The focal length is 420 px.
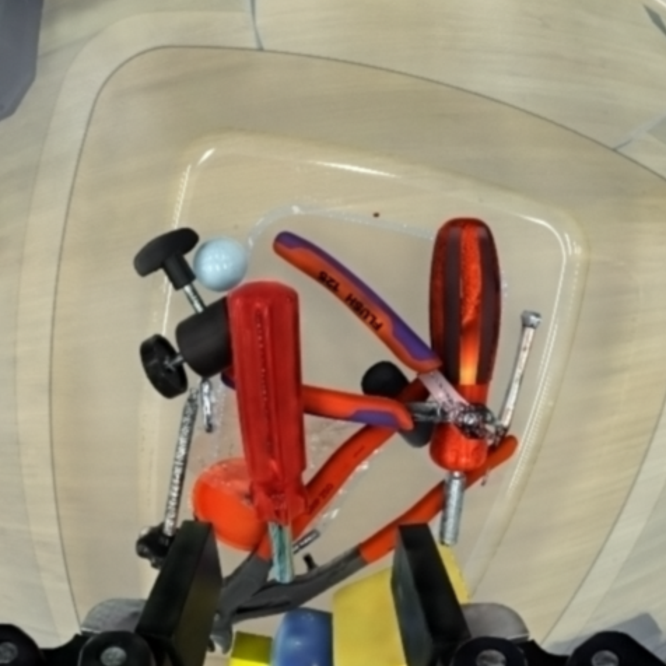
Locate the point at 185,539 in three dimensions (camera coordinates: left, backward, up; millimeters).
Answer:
(32, -80, -45)

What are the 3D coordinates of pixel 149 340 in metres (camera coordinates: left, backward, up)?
(0.080, -0.171, -0.003)

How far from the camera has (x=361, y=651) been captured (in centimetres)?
17.0

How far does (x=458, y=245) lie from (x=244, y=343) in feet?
0.306

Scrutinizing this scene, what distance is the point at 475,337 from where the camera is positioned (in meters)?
0.165

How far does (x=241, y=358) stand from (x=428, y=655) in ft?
0.385

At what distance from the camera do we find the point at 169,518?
0.636 feet

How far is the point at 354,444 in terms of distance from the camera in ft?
0.615

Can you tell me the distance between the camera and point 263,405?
0.510 feet

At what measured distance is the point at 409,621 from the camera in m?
0.070

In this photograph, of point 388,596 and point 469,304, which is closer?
point 469,304

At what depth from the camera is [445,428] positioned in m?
0.180

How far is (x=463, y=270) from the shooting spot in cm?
16.3

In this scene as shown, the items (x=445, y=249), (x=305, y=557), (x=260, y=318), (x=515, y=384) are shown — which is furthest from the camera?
(x=305, y=557)

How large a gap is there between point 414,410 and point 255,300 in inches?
3.25

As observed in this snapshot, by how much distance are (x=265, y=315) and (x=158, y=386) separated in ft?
0.206

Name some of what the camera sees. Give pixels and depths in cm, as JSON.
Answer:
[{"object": "small pale blue ball", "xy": [213, 263], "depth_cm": 16.5}]

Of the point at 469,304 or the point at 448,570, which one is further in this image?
the point at 448,570
